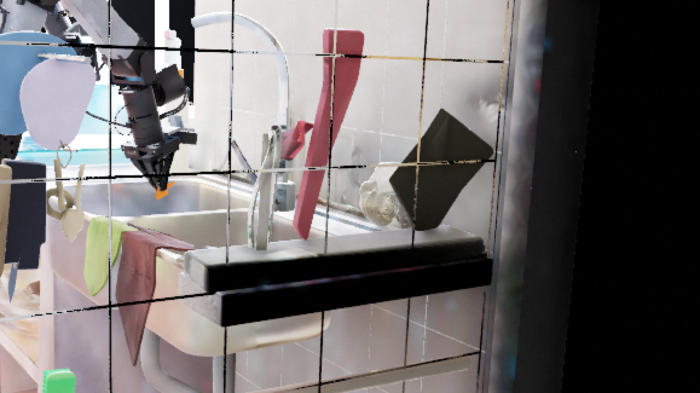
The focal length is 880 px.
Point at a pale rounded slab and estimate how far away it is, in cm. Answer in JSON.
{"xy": [61, 82], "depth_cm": 103.7}
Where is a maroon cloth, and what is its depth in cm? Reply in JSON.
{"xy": [142, 255], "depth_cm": 127.3}
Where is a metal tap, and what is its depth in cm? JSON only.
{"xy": [283, 75], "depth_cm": 158.7}
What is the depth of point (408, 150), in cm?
147.8
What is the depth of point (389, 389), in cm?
156.6
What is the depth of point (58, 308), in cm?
189.9
